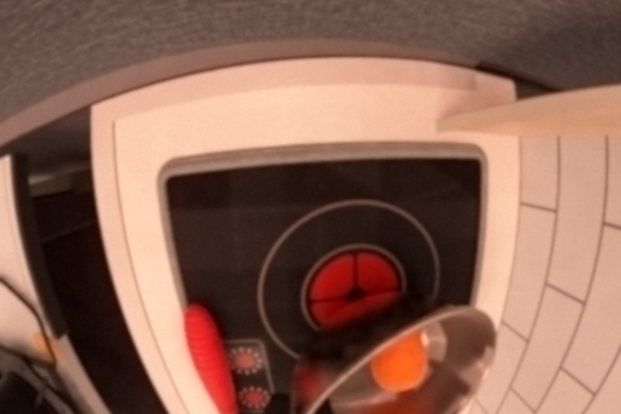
Input: how far do I still have to push forward to be even with the spoon
Output: approximately 1.0 in
Input: how far do I still have to push forward to be even with the cable at <15, 291>
Output: approximately 0.8 in
Input: Lateral shift needed to align the end effector with the spoon?
Output: 2.1 in to the left
Input: how far left or right do the fingers have to go to be in line with the cable at <15, 291>
Output: 9.7 in to the left
